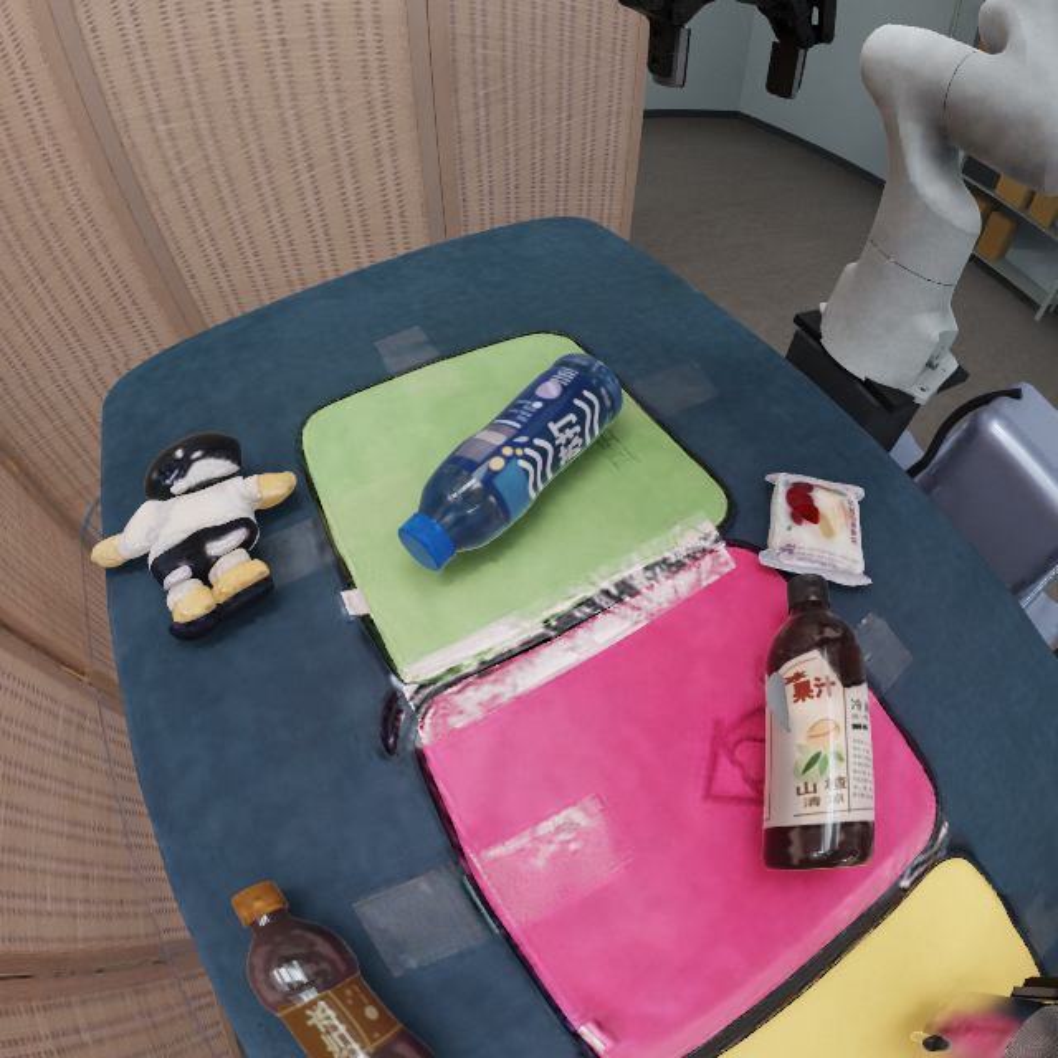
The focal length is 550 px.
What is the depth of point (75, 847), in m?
0.520
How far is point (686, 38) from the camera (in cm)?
19.7
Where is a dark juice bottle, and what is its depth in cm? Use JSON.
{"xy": [837, 729], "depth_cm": 25.8}
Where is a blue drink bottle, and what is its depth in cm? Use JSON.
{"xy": [534, 447], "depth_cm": 38.0}
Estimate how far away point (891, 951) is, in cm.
22.9
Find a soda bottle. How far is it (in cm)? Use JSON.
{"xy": [346, 1022], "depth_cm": 18.6}
